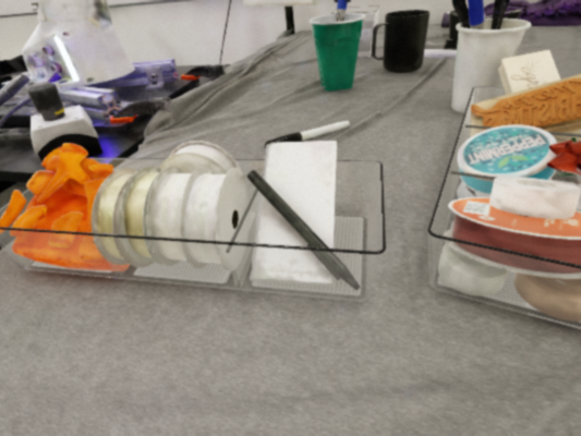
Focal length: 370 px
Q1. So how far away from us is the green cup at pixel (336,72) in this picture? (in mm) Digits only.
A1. 671

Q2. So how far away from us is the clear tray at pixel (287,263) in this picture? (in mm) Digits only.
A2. 258

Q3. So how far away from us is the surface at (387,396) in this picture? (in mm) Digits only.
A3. 216

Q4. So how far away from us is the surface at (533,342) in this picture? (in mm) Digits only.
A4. 244

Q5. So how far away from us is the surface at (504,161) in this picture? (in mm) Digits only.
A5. 329

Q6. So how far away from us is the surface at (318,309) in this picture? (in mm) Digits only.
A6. 274

